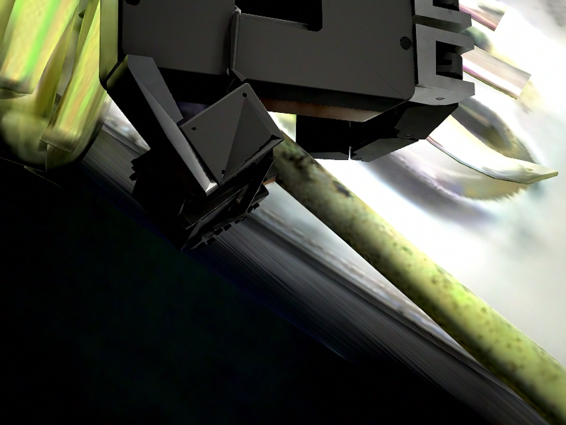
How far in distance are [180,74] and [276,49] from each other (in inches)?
1.49

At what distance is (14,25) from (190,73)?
0.196 meters

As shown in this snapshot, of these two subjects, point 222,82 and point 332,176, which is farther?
point 332,176

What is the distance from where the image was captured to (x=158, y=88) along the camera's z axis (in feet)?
0.806

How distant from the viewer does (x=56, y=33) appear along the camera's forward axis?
1.400 ft

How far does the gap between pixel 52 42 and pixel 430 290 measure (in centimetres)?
24.4

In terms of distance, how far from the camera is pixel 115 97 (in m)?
0.264

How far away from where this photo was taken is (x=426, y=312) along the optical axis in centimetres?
37.7

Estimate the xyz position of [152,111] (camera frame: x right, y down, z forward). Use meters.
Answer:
(-0.042, -0.032, 0.244)

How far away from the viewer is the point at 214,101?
11.66 inches

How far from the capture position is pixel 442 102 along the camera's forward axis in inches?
12.76

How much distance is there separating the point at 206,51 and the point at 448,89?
0.102 meters

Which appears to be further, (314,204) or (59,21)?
(59,21)

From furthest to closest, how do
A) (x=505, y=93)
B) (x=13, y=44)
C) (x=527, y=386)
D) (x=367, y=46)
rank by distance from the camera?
(x=505, y=93) → (x=13, y=44) → (x=527, y=386) → (x=367, y=46)

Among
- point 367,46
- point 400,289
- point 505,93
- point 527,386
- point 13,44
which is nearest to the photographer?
point 367,46

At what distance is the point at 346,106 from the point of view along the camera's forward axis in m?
0.306

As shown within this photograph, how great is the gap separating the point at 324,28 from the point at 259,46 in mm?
29

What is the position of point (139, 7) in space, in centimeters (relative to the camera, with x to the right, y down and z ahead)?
(-4.8, -6.9, 25.8)

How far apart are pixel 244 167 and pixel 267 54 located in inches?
1.89

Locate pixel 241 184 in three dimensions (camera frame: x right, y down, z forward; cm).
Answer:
(-1.6, -1.1, 29.9)

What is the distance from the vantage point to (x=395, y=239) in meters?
0.384

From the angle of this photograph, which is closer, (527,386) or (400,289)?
(527,386)

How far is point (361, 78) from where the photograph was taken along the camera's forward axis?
0.961 ft
